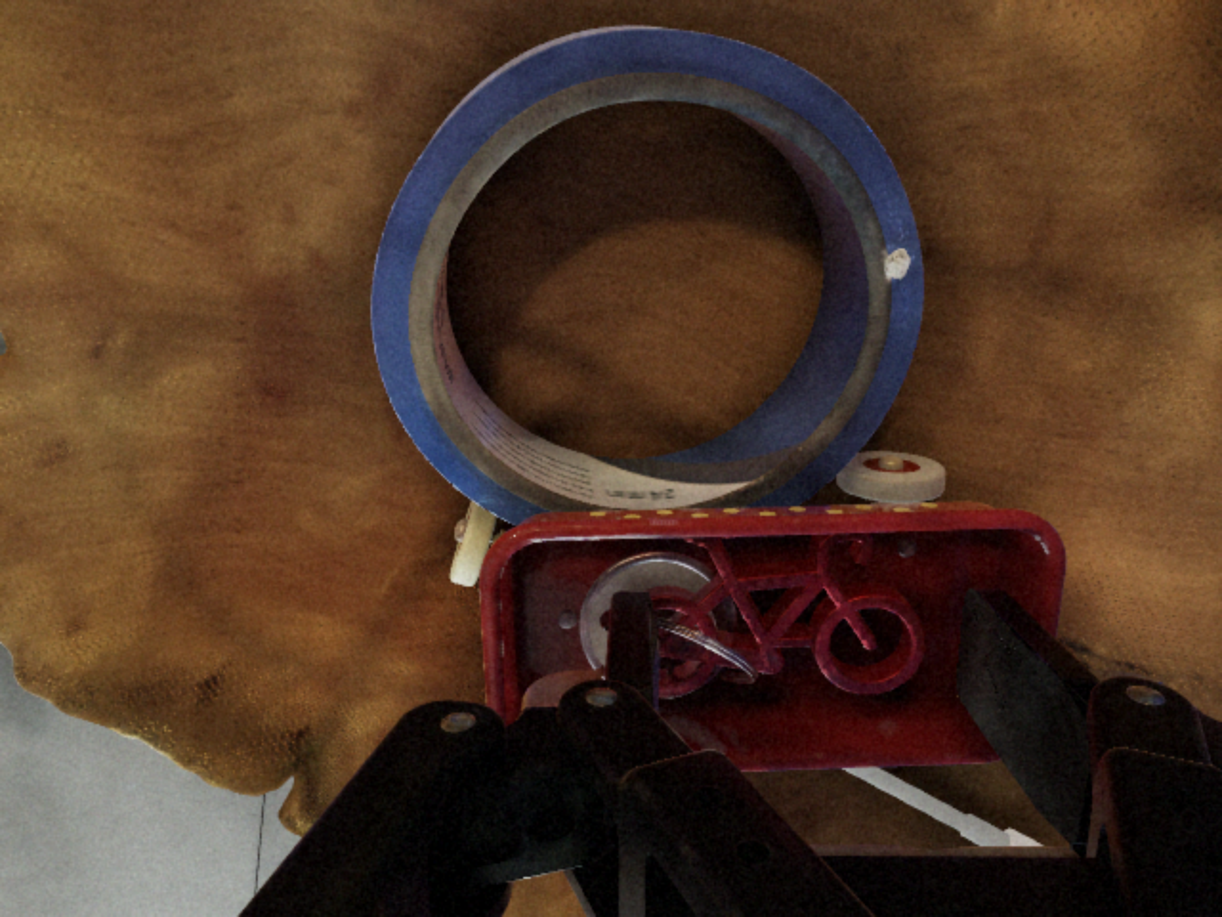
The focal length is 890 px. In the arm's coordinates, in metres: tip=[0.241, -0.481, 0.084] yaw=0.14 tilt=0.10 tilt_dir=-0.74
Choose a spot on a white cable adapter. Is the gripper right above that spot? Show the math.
White cable adapter: pixel (995, 835)
Going straight down, the gripper lands at: (794, 617)
Error right in the image: about 0.052 m
Error up in the image: about -0.063 m
Image right, in the arm's axes = (cos(yaw), sin(yaw)) = (cos(0.14), sin(0.14)) = (0.990, 0.140)
Image up, in the arm's axes = (-sin(yaw), cos(yaw)) = (-0.140, 0.990)
Move = error right * image right + error up * image up = 0.052 * (0.990, 0.140) + (-0.063) * (-0.140, 0.990) = (0.060, -0.055) m
Target = tip + move = (0.241, -0.481) + (0.060, -0.055) = (0.301, -0.536) m
Length of the move = sqrt(0.060^2 + (-0.055)^2) = 0.081 m
Lined up (within 0.02 m)? 0.081 >= 0.02, so no
